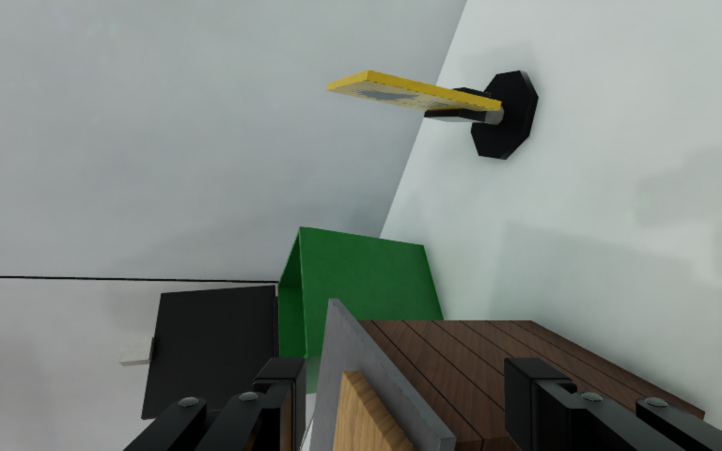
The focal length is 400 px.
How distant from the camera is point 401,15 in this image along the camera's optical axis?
0.325 m

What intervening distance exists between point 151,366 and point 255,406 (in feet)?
1.065

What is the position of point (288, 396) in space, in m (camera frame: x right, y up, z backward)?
(-0.014, -0.034, -0.079)

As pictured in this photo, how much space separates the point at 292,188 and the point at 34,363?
0.347 m

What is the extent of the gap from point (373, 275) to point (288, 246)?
0.145 m

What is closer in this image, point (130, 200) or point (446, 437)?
point (446, 437)

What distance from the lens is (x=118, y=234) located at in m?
0.372

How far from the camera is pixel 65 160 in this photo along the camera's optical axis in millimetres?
322

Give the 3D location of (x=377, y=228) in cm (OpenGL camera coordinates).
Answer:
(1.8, -0.4, -45.1)

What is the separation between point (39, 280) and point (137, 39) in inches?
9.84

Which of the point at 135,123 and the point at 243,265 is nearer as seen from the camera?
the point at 135,123

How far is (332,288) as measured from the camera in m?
0.297

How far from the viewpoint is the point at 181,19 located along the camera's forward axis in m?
0.288

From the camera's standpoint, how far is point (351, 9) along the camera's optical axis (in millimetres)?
313

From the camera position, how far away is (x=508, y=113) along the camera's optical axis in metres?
0.260

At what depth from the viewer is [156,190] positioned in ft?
1.170

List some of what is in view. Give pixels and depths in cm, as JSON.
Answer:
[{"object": "sign stand", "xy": [512, 122], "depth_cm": 25.5}]

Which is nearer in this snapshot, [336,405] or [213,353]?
[336,405]
